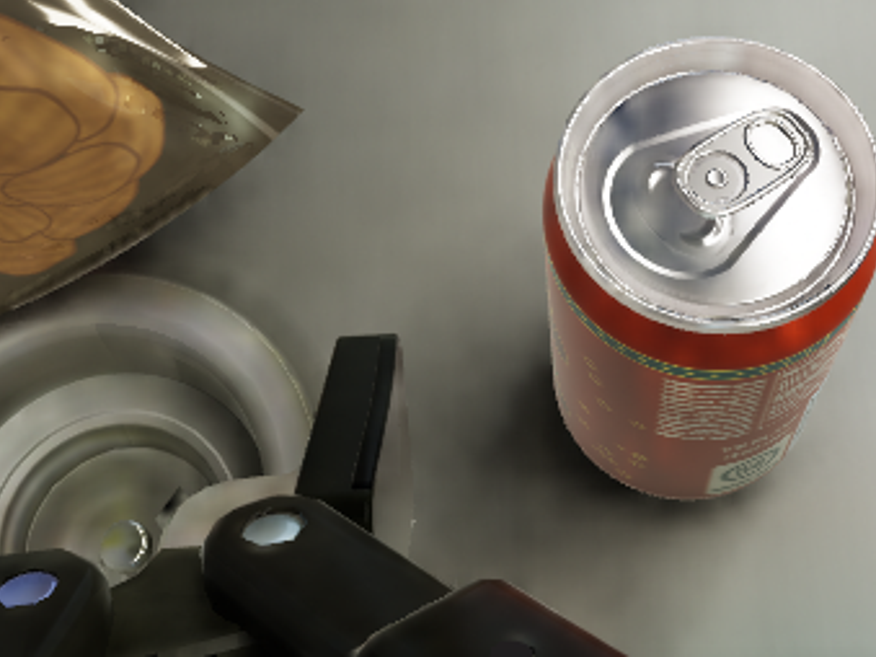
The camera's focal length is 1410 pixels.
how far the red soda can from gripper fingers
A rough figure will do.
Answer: Approximately 6 cm
